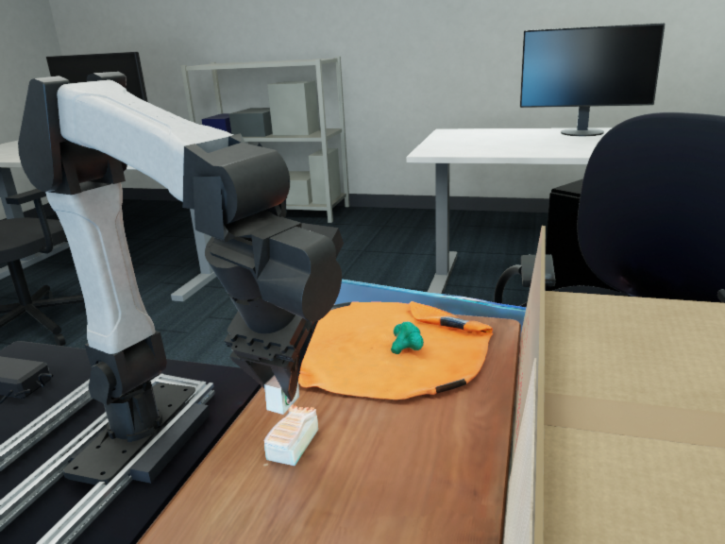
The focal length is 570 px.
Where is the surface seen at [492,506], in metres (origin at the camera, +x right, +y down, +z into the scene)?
(0.130, 0.235, 0.573)

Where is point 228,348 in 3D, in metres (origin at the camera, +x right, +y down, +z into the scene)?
(-0.581, 0.334, 2.487)

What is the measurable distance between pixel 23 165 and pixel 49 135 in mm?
77

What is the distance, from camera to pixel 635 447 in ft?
1.459

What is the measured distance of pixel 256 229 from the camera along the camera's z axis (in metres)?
0.494

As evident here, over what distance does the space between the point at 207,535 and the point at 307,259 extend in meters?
0.303

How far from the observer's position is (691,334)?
598mm

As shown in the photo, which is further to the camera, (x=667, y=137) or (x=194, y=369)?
(x=667, y=137)

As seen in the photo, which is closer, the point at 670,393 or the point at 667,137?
the point at 670,393

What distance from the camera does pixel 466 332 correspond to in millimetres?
898

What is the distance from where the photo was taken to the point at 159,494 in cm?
68.8

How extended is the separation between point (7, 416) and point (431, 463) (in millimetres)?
646

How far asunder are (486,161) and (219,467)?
79.01 inches

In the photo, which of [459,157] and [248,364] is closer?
[248,364]

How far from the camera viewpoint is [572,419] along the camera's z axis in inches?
18.86

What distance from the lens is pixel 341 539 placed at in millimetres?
545

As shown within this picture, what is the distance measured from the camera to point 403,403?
0.739m
